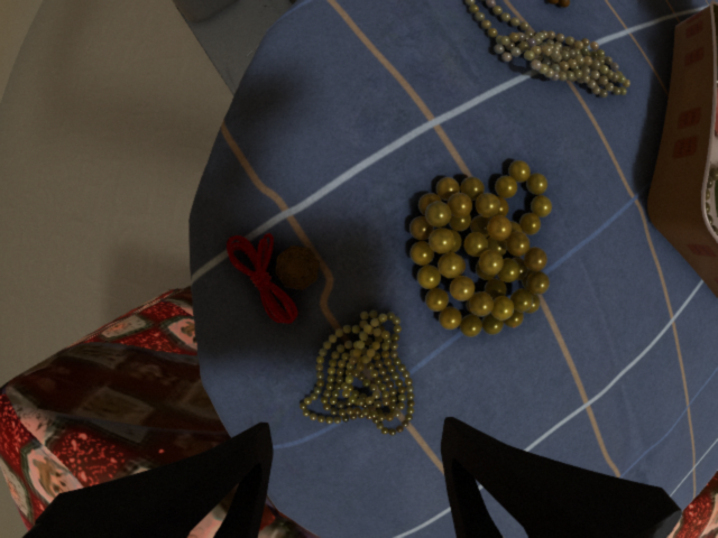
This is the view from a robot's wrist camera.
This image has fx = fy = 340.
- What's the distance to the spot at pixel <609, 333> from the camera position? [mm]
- 164 mm
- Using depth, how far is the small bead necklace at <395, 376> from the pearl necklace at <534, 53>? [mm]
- 180 mm
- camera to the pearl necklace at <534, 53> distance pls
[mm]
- 132 mm
